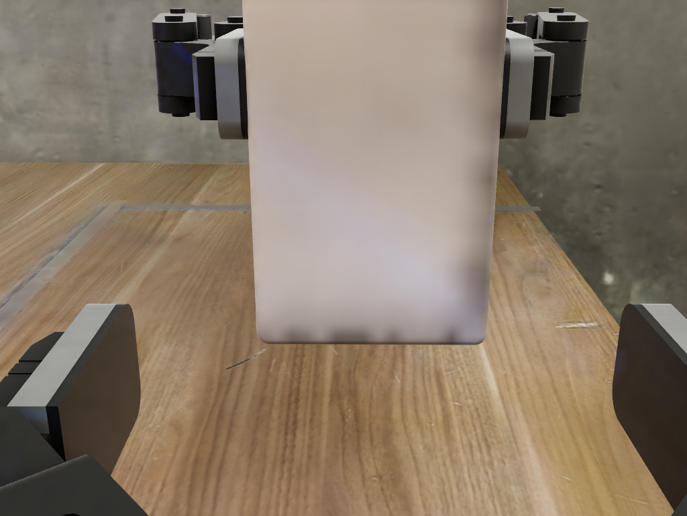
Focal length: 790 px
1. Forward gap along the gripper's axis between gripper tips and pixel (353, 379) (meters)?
0.320 meters along the approach axis.
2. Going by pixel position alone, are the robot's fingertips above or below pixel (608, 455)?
The robot's fingertips appear above pixel (608, 455) in the picture.
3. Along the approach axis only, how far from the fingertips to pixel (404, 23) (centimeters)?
About 3.9 centimeters along the axis.
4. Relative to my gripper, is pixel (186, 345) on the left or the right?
Left for pixel (186, 345).
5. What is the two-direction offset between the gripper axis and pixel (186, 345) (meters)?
Go 0.117 meters to the left and 0.182 meters down.
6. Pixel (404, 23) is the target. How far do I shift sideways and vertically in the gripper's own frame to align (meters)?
To center pixel (404, 23) on the tool axis, the gripper moves 0.007 meters to the right and 0.054 meters up.
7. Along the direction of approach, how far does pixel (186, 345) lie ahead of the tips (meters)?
0.369 meters more.
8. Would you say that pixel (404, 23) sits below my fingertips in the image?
No.
